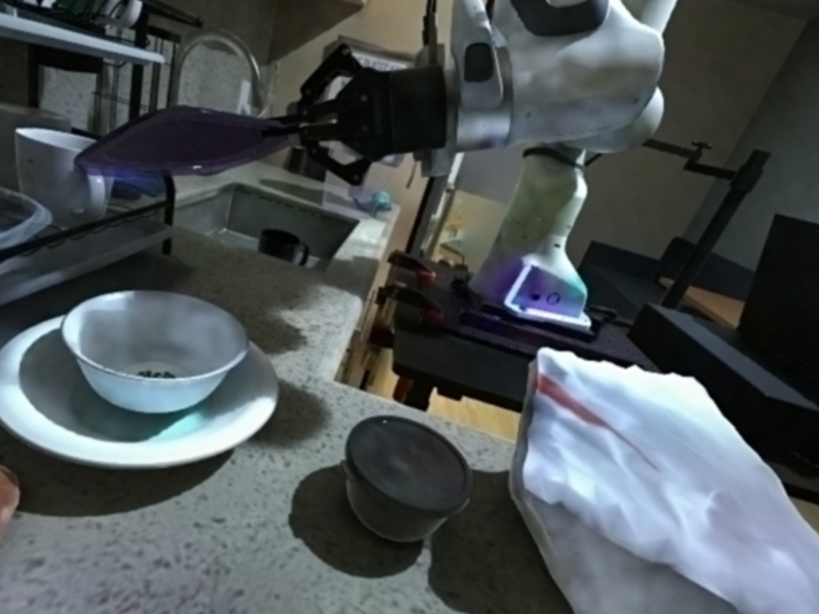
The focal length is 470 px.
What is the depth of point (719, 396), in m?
0.729
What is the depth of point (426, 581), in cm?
33.8
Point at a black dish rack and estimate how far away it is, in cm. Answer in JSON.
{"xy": [178, 14], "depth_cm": 56.6}
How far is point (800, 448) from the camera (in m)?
0.670
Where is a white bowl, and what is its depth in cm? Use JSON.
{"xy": [146, 341], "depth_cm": 46.2}
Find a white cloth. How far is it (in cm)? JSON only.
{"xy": [622, 448], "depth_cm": 35.7}
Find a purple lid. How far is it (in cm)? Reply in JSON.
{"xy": [172, 136], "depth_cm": 41.0}
